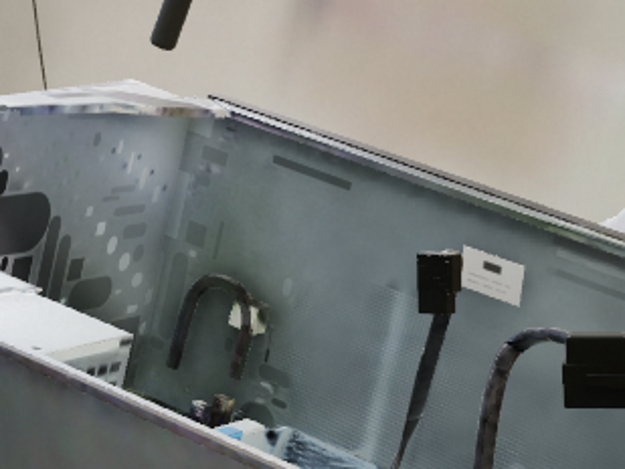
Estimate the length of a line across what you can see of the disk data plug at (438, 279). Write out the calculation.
Actual size ~ 2.0 cm
Opposite edges: (438, 253), (438, 314)
Size in the image = 314 - 253 = 61 px
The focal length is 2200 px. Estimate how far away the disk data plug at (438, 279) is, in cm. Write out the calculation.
Distance = focal length * actual size / size in the image = 2200 * 2.0 / 61 = 72.1 cm
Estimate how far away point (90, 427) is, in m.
0.623
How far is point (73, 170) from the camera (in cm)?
100.9
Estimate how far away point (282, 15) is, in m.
2.380
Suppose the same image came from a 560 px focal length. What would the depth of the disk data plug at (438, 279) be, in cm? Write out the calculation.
Distance = focal length * actual size / size in the image = 560 * 2.0 / 61 = 18.4 cm
